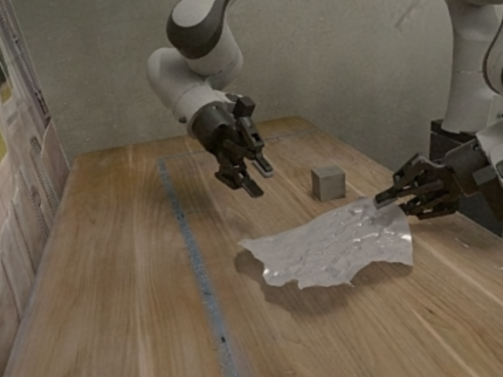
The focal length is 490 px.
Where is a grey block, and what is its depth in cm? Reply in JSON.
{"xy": [323, 189], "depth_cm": 94.9}
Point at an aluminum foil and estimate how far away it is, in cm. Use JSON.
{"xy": [312, 255], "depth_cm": 75.1}
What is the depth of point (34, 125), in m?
1.216
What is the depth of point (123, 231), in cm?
95.2
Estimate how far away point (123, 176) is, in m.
1.264
